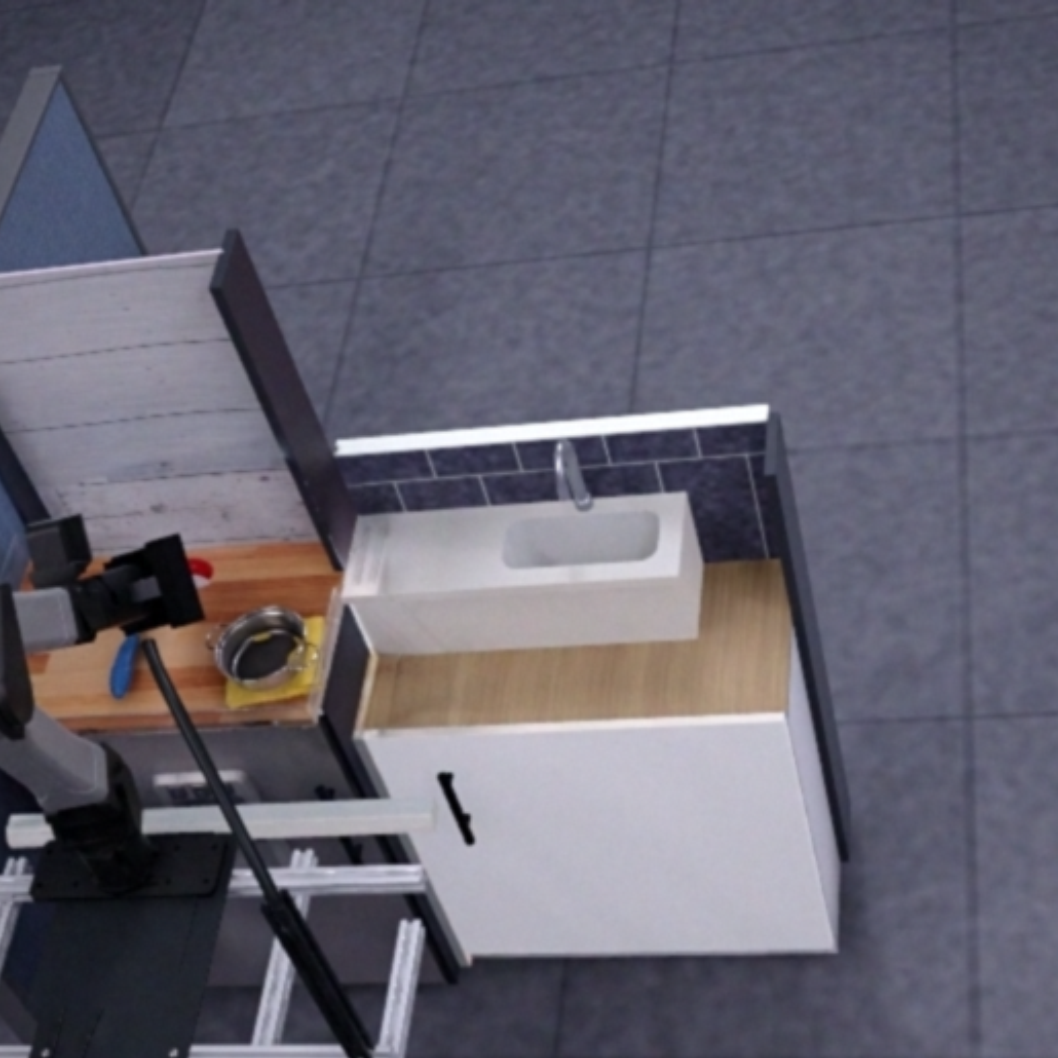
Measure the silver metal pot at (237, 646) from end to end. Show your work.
Real size ≈ 9.8 cm
Opposite edges: (221, 671), (303, 626)
Size in pixels = sqrt((303 - 221)^2 + (671 - 626)^2) = 94 px
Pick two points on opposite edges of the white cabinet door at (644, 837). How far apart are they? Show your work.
Real size ≈ 45.7 cm
Opposite edges: (415, 847), (809, 830)
Size in pixels = sqrt((809 - 415)^2 + (847 - 830)^2) = 394 px
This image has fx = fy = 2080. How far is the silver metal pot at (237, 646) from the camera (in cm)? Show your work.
Depth = focal length * real size / size in pixels = 2080 * 9.8 / 94 = 216.9 cm
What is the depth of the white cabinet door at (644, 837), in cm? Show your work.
Depth = focal length * real size / size in pixels = 2080 * 45.7 / 394 = 241.3 cm
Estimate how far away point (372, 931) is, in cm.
251.0
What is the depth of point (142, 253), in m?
2.838
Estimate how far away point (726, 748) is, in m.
2.194
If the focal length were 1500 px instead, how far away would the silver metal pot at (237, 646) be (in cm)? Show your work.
Depth = focal length * real size / size in pixels = 1500 * 9.8 / 94 = 156.4 cm
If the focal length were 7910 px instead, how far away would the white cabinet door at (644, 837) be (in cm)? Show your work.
Depth = focal length * real size / size in pixels = 7910 * 45.7 / 394 = 917.5 cm
